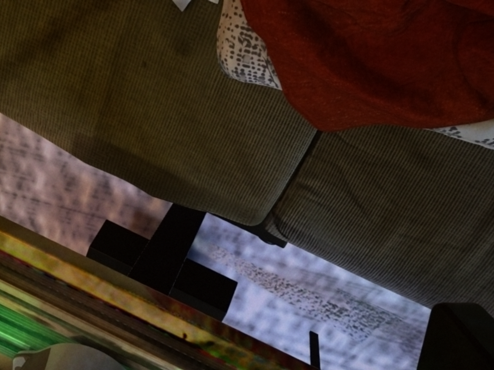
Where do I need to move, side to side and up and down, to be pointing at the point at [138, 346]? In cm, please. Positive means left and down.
(7.1, 29.1)
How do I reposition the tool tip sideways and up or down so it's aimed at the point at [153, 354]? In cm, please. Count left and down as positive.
(5.4, 29.8)
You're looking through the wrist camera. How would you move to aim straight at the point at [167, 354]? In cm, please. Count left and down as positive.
(3.8, 30.4)
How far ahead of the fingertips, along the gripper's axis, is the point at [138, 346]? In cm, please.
31.0
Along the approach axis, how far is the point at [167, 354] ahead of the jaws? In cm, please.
31.1
